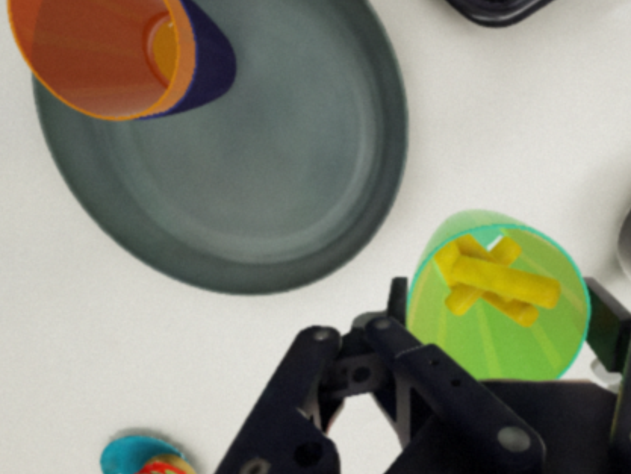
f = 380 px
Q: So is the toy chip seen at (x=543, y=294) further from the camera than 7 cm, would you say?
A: yes
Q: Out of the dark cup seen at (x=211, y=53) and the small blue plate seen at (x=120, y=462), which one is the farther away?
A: the small blue plate
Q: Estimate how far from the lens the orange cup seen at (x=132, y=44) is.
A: 27.9 cm
